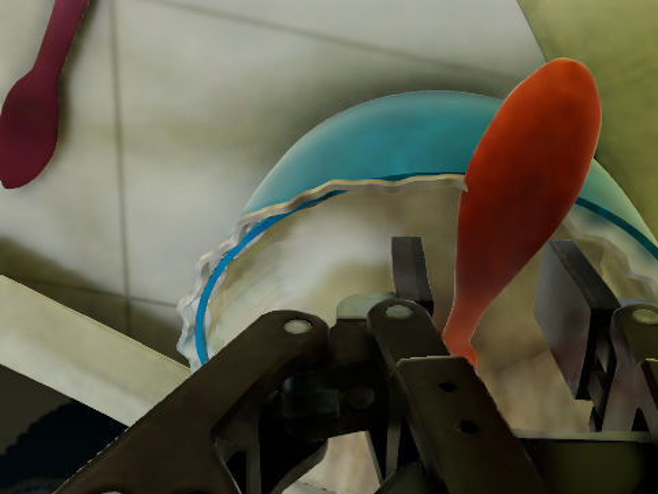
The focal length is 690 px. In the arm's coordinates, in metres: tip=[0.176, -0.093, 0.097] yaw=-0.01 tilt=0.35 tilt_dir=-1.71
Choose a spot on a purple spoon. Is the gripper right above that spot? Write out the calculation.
Purple spoon: pixel (38, 96)
Going straight down, the gripper lands at: (470, 232)
Error right in the picture ≈ -0.113 m
Error up in the picture ≈ 0.027 m
Picture right, in the arm's axes = (cos(yaw), sin(yaw)) = (cos(-0.01), sin(-0.01)) = (1.000, -0.010)
Picture up, in the arm's axes = (-sin(yaw), cos(yaw)) = (0.010, 1.000)
Move = error right × picture right + error up × picture up = -0.113 × (1.000, -0.010) + 0.027 × (0.010, 1.000) = (-0.113, 0.028) m
New position = tip + move = (0.176, -0.093) + (-0.113, 0.028) = (0.063, -0.065) m
Length of the move = √((-0.113)² + 0.028²) = 0.116 m
Lined up (within 0.02 m)? 0.116 ≥ 0.02, so no
